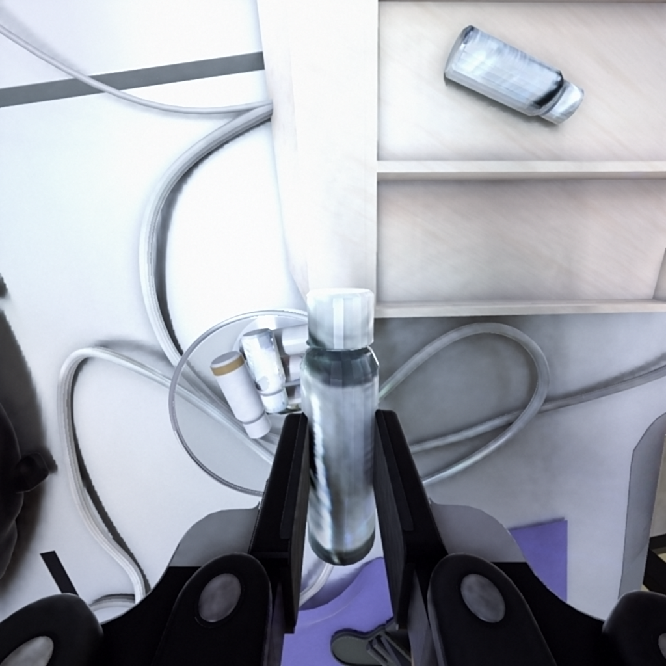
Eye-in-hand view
Q1. Depth to point 298,430, please. (in millimeters) Spell it out.
A1. sixty-eight millimetres

Q2. Estimate how far from the lens the small bottle at 276,400 is. (in millimeters) Spell it out.
A2. one hundred ninety millimetres

Q3. Guess how far point 282,81 is from the lens. (in millimeters) Spell it out.
A3. one hundred sixty millimetres

